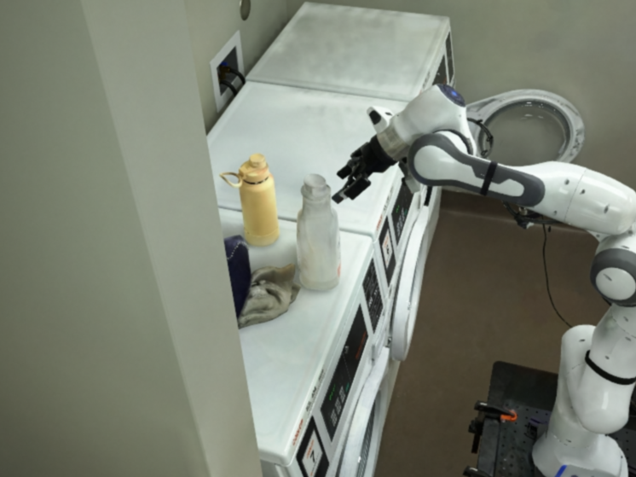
Prompt: Camera-to-translucent laundry detergent jug at pixel 317,222 range?
[a] 14.46 metres
[b] 3.30 metres
[c] 1.58 metres
[d] 6.91 metres
Response: c

Prompt: hey which is further back, pixel 474,46 or the yellow water bottle at pixel 265,219
[a] pixel 474,46
[b] the yellow water bottle at pixel 265,219
Response: a

Prompt: How far from the camera would you say the grey cloth at pixel 267,305 is?
[a] 6.83 metres
[b] 3.35 metres
[c] 0.81 metres
[d] 1.65 metres
Response: d

Prompt: Is pixel 633,470 less than 4 metres out from the lens?
[a] No
[b] Yes
Response: b

Prompt: depth check: pixel 615,465 beyond pixel 635,235?
[a] No
[b] Yes
Response: b

Prompt: Measure the straight-line distance from pixel 635,235 to the yellow water bottle at pixel 265,219.
[a] 0.59 metres
[b] 0.89 metres
Response: b

Prompt: Give me the range from the camera to pixel 332,427.
[a] 1.62 metres
[b] 0.46 metres
[c] 0.86 metres
[d] 0.25 metres
Response: a

Prompt: Which object lies further away from the lens, pixel 308,181 or pixel 392,255?
[a] pixel 308,181
[b] pixel 392,255
Response: b

